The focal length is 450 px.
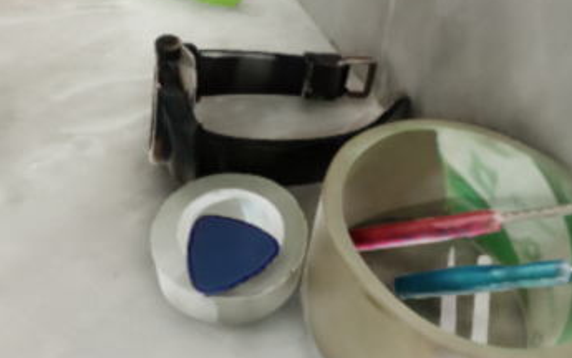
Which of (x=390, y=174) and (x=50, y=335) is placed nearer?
(x=50, y=335)

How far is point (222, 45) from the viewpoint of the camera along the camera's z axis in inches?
10.38

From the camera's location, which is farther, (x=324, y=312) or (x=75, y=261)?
(x=75, y=261)

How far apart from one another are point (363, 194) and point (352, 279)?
6.3 cm

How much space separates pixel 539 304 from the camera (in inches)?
5.83

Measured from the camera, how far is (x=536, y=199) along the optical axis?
0.479 feet

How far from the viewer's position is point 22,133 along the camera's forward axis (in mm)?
198

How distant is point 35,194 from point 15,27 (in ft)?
0.45

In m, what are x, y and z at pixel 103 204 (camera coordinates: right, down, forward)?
(-0.071, 0.010, 0.174)

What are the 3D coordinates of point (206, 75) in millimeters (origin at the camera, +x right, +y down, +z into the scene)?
(-36, -47, 203)

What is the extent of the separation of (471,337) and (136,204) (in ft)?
0.43

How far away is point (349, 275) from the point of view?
106mm

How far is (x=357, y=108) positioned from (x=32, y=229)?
0.517 ft

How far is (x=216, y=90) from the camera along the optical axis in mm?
211

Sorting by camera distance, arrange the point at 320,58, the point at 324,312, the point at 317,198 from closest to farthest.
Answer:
the point at 324,312
the point at 317,198
the point at 320,58

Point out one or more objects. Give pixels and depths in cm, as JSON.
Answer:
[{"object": "blue mini screwdriver", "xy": [430, 282], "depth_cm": 14.4}, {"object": "packing tape roll", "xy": [387, 169], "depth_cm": 15.9}, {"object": "blue triangular pick", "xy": [237, 259], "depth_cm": 13.9}, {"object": "black watch", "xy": [186, 78], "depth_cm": 16.0}]

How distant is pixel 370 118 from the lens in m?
0.23

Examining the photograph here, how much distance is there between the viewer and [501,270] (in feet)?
0.42
